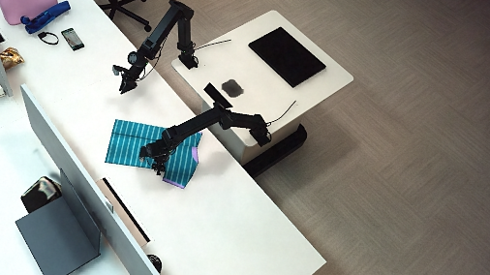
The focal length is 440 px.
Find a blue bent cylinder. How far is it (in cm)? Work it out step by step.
Pixel: (36, 23)
Opposite edges: (26, 25), (70, 9)
Apparent size = √((70 - 26)² + (25 - 9)²) = 47 px
Real size ≈ 28.1 cm
Depth = focal length · real size / apparent size = 440 · 28.1 / 47 = 263.1 cm
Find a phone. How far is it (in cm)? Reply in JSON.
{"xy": [68, 34], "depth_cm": 244.4}
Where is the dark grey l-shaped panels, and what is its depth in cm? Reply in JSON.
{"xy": [54, 250], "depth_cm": 175.9}
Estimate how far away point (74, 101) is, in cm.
221.6
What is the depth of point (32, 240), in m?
1.77
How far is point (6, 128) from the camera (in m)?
2.10
